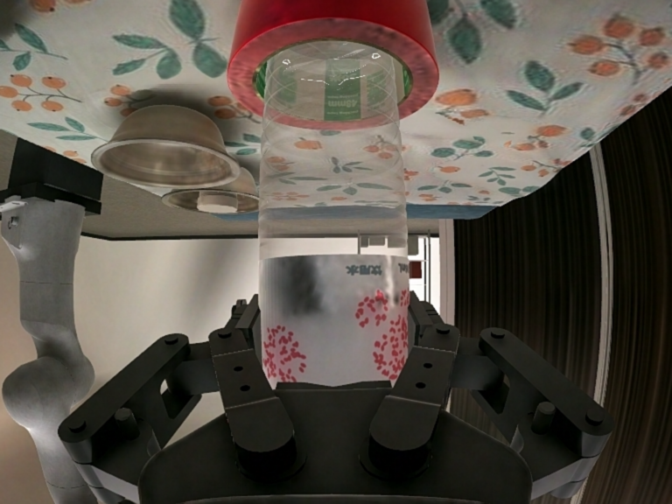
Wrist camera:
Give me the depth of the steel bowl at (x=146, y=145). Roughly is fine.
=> 29cm.
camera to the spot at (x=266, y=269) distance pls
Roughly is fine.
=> 13cm.
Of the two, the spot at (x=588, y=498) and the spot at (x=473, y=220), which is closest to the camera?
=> The spot at (x=588, y=498).
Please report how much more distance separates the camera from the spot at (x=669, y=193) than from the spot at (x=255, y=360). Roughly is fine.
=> 19cm.
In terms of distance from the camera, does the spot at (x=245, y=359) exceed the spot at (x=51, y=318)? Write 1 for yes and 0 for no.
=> 0
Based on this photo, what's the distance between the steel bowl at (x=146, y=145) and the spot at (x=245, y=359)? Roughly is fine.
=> 29cm.
